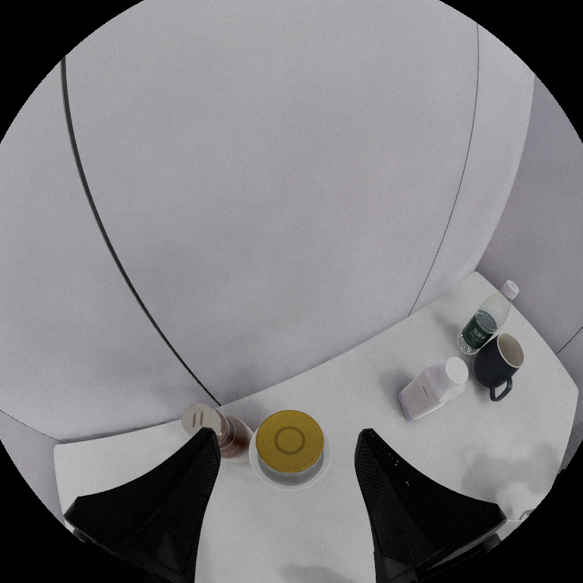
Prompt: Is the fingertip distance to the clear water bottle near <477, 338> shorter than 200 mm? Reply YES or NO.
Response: NO

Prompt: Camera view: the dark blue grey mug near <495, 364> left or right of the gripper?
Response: right

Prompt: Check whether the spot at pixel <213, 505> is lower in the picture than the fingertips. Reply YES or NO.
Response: YES

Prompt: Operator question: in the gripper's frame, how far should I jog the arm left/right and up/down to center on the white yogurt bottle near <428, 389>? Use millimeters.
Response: 182 mm to the right; 78 mm down

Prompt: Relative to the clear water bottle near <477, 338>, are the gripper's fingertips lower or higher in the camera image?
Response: lower

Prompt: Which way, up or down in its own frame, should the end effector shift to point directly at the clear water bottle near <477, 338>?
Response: down

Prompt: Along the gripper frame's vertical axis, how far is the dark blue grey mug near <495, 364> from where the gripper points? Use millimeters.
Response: 82 mm down

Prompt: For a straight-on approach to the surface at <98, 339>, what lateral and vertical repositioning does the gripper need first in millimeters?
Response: 167 mm to the left; 19 mm up

